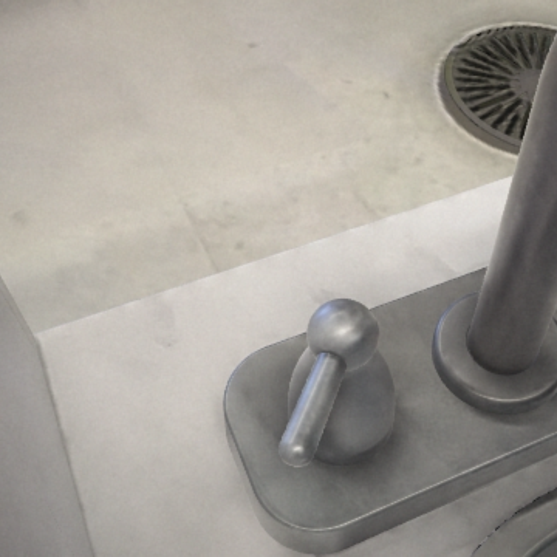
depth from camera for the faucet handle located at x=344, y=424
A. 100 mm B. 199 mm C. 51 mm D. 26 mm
B.
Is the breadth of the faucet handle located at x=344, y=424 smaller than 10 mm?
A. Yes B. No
B.
